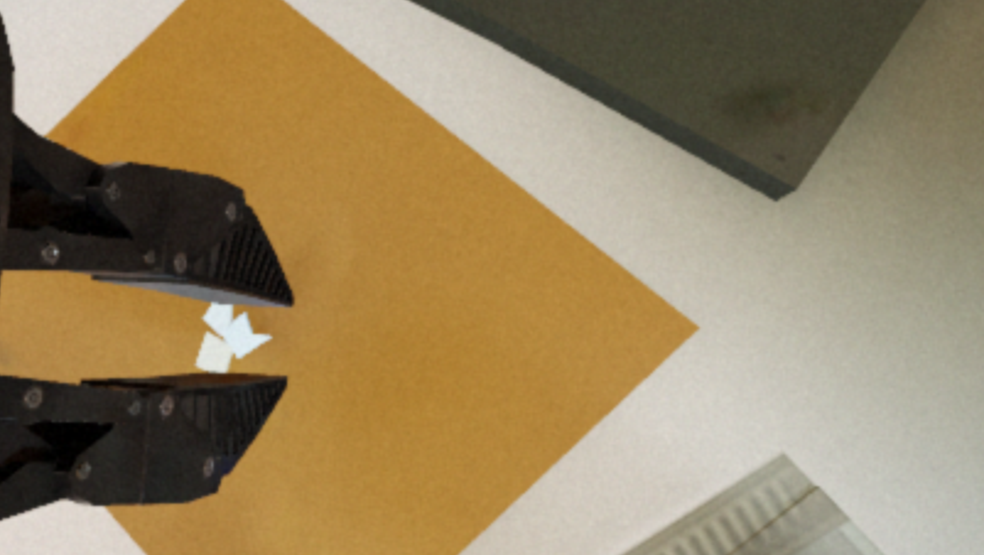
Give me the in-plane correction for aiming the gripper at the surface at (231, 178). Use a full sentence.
Getting the TCP in line with the surface at (231, 178) takes 20 millimetres to the left and 64 millimetres up.
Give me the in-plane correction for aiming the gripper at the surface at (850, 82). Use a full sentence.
Getting the TCP in line with the surface at (850, 82) takes 206 millimetres to the right and 88 millimetres up.
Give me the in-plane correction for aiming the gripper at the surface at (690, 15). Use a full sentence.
Getting the TCP in line with the surface at (690, 15) takes 153 millimetres to the right and 114 millimetres up.
